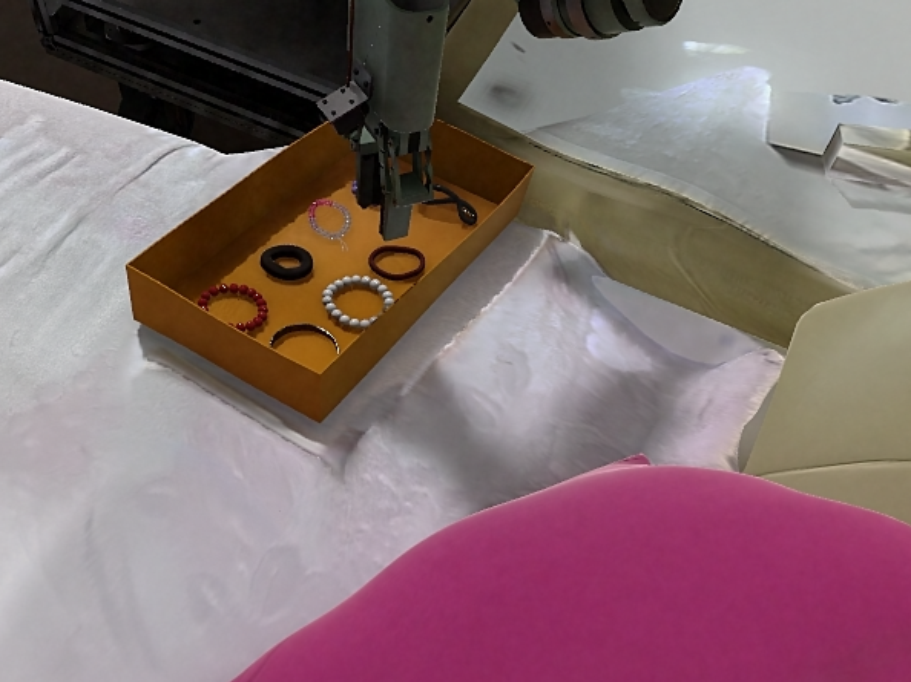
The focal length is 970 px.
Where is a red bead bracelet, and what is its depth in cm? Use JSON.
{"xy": [223, 290], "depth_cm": 88.1}
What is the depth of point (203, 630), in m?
0.740
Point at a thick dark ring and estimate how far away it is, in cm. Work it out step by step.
Position in the image: (292, 272)
Opposite edges: (259, 262), (312, 262)
Size in the image = 312 − 259 = 53 px
Real size ≈ 4.9 cm
Depth = focal length × real size ÷ size in the image = 970 × 4.9 ÷ 53 = 89.7 cm
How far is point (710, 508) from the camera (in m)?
0.587
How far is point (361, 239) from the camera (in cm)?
95.8
